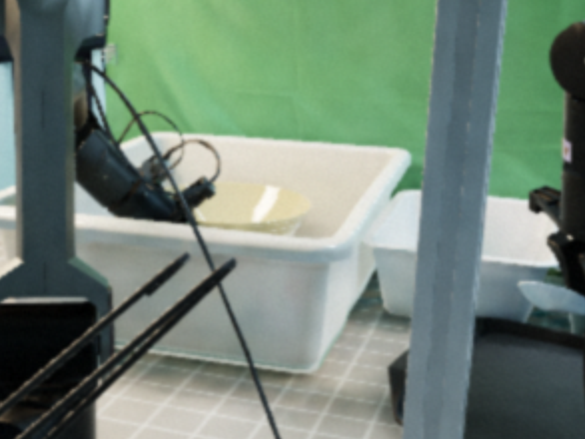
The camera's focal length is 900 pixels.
The distance from the camera to point column 538, row 378 is 91.4 centimetres.
The camera is separated from the spoon at pixel column 544, row 302 by 76.7 centimetres.
Point column 536, row 100 and the spoon at pixel column 544, row 302 sit about 56.3 centimetres from each other.
From the lens, point column 404, row 314 is about 107.5 centimetres away.
The 3D distance between point column 538, row 378 and point column 560, row 132 comes to 46.5 centimetres.
Ranking point column 278, row 346 and point column 512, row 180 by depth, the farther comes out as point column 512, row 180.
The real-world distance between point column 278, row 346 and point column 512, row 180 is approximately 54.9 centimetres.
